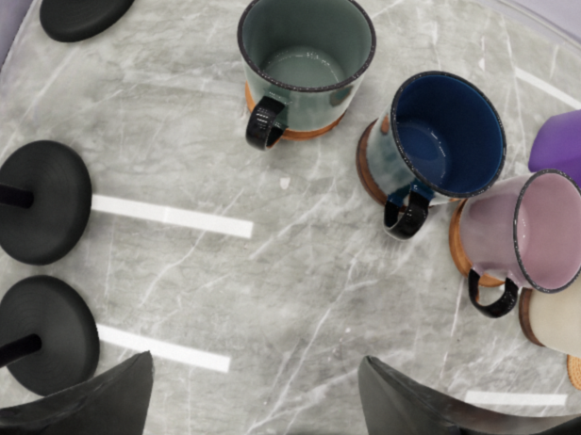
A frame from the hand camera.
**What's the forward offset of the pink cup at column 536, row 248 from the fingertips along the tool axis? [cm] No need to be exact.**
12 cm

**I'm aiming for the blue cup at column 451, row 120: left or right from here?**
right

**How far sideways must you move the gripper to be aligned with the pink cup at column 536, row 248? [cm] No need to be exact.**
right: 25 cm

**How far sideways must you move the gripper to be aligned with the black stand at column 63, row 351? [cm] No need to be exact.**
left: 17 cm

**Which of these is nearer to the robot's fingertips: the grey-green cup at column 318, row 60 or the spot at column 30, row 45?**
the grey-green cup at column 318, row 60

**fingers to the spot at column 310, row 426 how far
[cm] No need to be exact.**
21 cm

**How far away along the pointing direction is the blue cup at column 451, row 120 from the gripper fingertips? [cm] No need to be exact.**
18 cm

